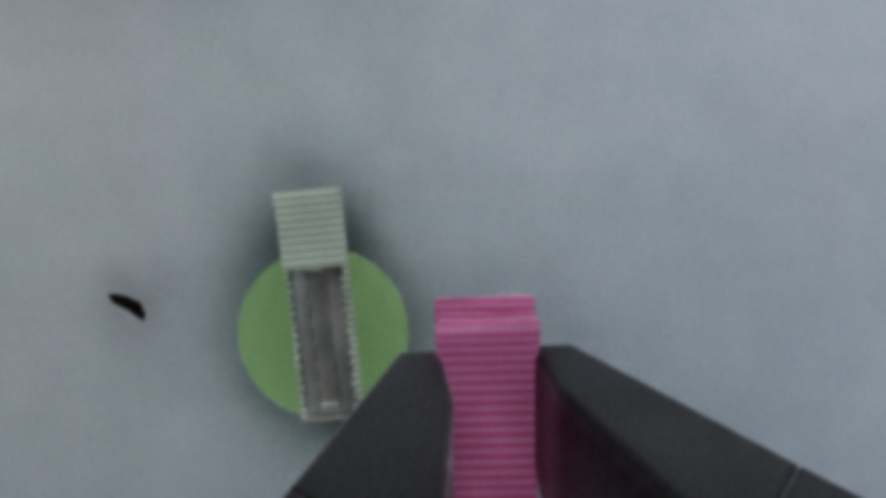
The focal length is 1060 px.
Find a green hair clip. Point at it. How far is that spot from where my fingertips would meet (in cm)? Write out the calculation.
Where the fingertips would meet: at (472, 399), depth ≈ 10.8 cm
Green hair clip: at (342, 315), depth ≈ 15.3 cm
Forward = object depth − fingertip depth = 15.3 − 10.8 = 4.5 cm
Right of the fingertips ≈ -1.3 cm
Down from the fingertips ≈ -0.4 cm
Straight-line distance = √(forward² + right² + down²) = √(4.5² + (-1.3)² + (-0.4)²) = 4.7 cm
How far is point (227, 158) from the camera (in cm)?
16.4
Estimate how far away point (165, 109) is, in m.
0.164
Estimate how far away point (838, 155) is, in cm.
15.6
